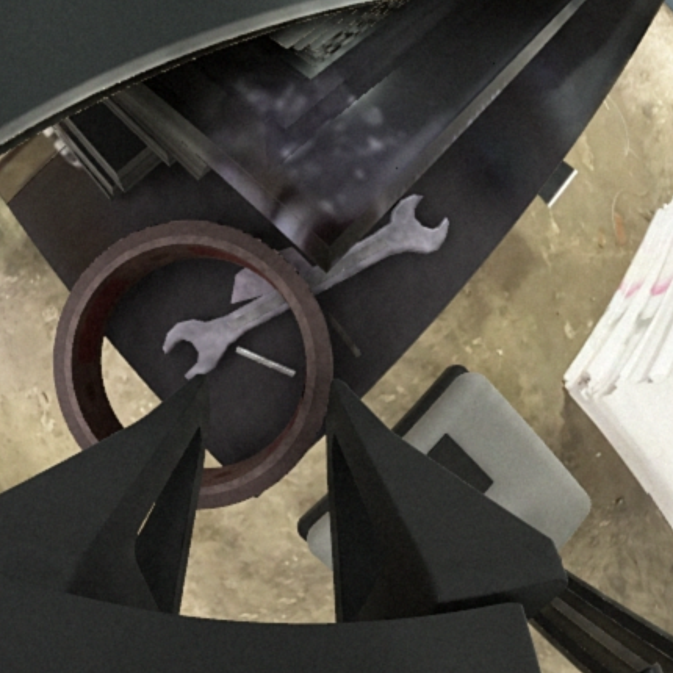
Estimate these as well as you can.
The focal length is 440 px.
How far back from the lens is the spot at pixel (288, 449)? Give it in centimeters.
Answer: About 13.2 cm from the camera.
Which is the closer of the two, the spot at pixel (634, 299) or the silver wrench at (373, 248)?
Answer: The nearer one is the silver wrench at (373, 248).
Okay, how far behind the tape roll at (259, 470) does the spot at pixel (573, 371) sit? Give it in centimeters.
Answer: Close to 87.5 cm.
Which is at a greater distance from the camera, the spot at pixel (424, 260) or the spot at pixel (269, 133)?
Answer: My answer is the spot at pixel (424, 260).
